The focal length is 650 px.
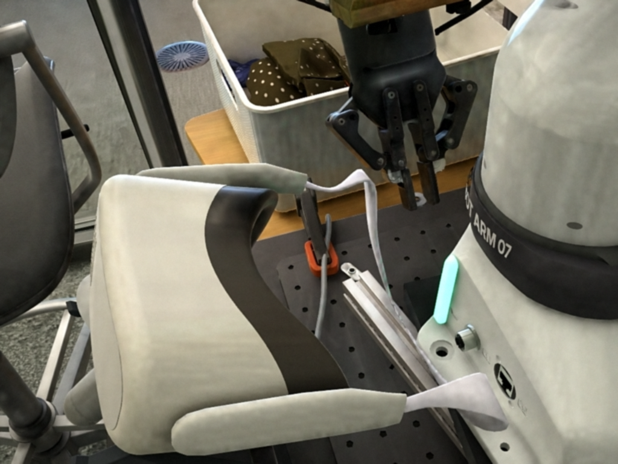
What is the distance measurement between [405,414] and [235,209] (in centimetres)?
21.1

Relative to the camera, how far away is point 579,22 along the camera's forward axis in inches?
11.87

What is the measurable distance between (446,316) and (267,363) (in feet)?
0.640

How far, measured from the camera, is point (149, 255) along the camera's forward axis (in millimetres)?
325

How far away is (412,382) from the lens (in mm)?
485

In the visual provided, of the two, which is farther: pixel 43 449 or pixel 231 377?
pixel 43 449

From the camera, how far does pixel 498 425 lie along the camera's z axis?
35.1 centimetres

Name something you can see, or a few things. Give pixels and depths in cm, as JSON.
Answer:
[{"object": "clamp", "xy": [312, 232], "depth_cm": 58.4}, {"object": "headset", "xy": [172, 269], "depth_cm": 32.3}]

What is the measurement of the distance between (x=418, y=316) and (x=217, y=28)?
558 mm

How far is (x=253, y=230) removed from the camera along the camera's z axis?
44.0cm

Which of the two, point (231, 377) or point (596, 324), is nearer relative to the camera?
point (231, 377)

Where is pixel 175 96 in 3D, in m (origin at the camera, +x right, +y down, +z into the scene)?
(-0.455, -0.459, 2.207)

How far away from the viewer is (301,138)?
694mm

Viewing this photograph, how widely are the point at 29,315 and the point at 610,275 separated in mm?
1182

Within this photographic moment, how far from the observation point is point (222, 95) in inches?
34.79

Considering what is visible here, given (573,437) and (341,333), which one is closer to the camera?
(573,437)

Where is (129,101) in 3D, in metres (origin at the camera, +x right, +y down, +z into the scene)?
(-0.390, -0.282, 1.409)

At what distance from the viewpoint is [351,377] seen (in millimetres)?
502
